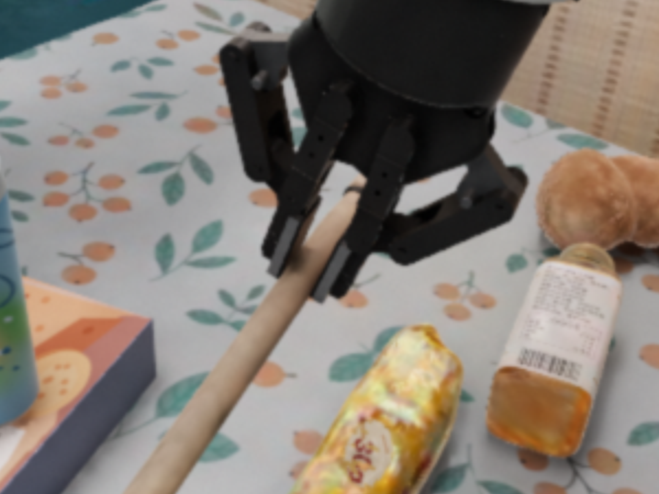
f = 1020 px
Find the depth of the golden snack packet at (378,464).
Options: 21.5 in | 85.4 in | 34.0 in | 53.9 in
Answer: 21.5 in
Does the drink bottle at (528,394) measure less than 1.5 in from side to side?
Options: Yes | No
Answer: No
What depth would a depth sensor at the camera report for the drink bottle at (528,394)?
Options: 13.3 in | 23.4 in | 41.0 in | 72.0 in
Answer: 23.4 in
